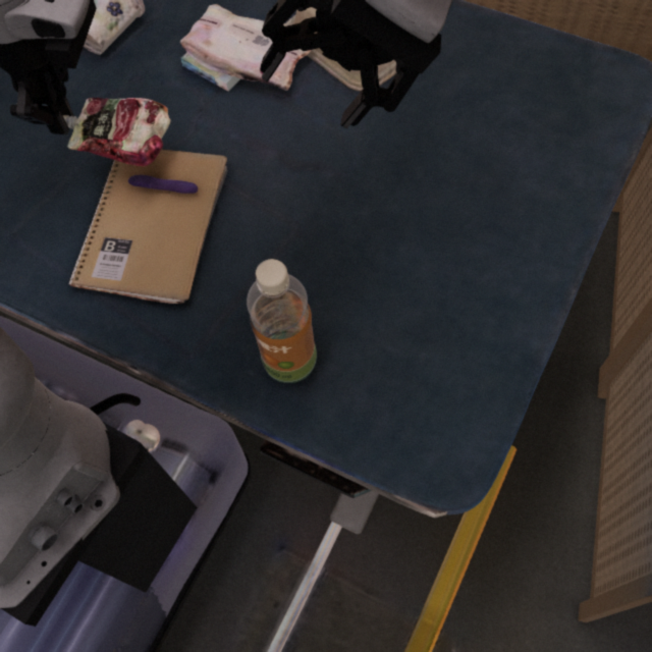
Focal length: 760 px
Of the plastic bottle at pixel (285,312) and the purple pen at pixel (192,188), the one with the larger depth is the purple pen.
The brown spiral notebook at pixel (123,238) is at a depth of 96.4 centimeters.
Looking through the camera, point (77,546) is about 79.3 centimeters away.
